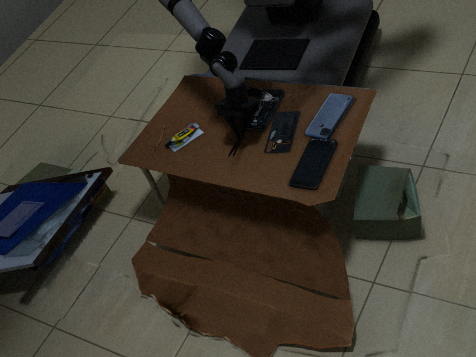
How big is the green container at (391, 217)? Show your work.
Real span ≈ 19.7 cm
Edges: (387, 239), (388, 166)
Span in the image = √((388 − 387)² + (239 − 166)²) = 73 px
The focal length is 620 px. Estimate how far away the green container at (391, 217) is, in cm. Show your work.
Distance from the camera = focal length × real span / span in the image = 620 × 19.7 / 73 = 167.3 cm
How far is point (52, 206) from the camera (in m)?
1.894
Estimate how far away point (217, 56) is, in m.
1.532
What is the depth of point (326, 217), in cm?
171.7
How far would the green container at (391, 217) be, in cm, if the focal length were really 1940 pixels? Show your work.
Distance from the camera = focal length × real span / span in the image = 1940 × 19.7 / 73 = 523.5 cm
